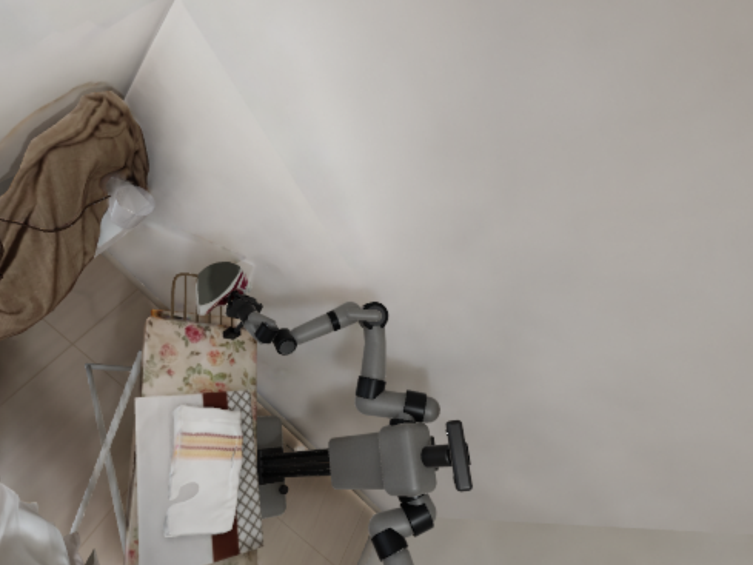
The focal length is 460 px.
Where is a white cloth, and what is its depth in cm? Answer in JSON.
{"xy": [159, 431], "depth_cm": 126.7}
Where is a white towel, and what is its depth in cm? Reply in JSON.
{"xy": [207, 459], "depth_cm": 131.4}
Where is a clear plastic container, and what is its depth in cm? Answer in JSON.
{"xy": [136, 208], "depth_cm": 147.4}
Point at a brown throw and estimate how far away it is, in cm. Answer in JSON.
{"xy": [70, 168], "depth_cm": 118.9}
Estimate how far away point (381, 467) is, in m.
1.382
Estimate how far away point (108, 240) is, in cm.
143.9
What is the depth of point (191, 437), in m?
1.292
